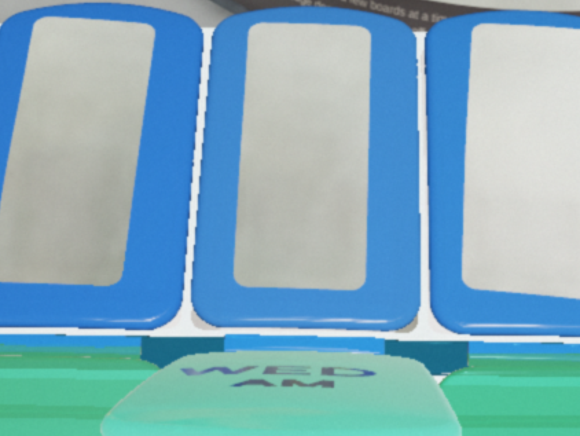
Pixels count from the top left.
Q: For this image, determine the depth of point column 276, row 256. A rough figure will do. Spell it out.
A: Twelve centimetres.
Q: So how far away from us is point column 37, row 51 in this picture? A rough figure will do. Spell it out.
A: Thirteen centimetres.
Q: In this picture, how far from the camera is point column 46, row 101? A rough figure will do. Spell it out.
A: Thirteen centimetres.
Q: Guess how far point column 473, row 149 is from the lens. A rough figure will do. Spell it out.
A: Twelve centimetres.
Q: Quick sanity check: point column 364, row 160 more than 20 centimetres out from the camera? Write 1 for yes and 0 for no.
A: 0
Q: What's the depth to point column 270, row 63? A rough figure will do. Spell it out.
A: Thirteen centimetres.
Q: Please tell me the depth of point column 304, row 52 as seen from the camera. A rough figure will do. Spell it out.
A: Thirteen centimetres.
Q: Please compute the straight-line distance between point column 304, row 52 and point column 46, row 101. A rough figure will do. Spell it out.
A: Three centimetres.
